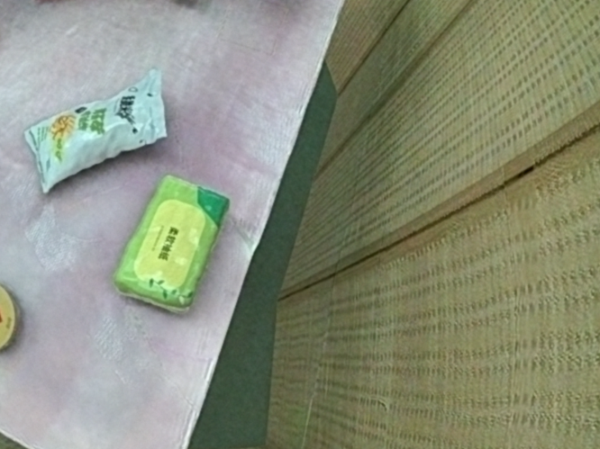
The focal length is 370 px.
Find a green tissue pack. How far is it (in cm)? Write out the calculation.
Position in the image: (180, 209)
Opposite edges: (136, 230), (207, 258)
Size in the image = sqrt((207 - 136)^2 + (258 - 230)^2) = 76 px
True size ≈ 8.0 cm
Depth = focal length * true size / size in the image = 370 * 8.0 / 76 = 38.9 cm
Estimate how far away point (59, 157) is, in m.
0.378
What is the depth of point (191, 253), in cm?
36.6
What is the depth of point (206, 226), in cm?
38.3
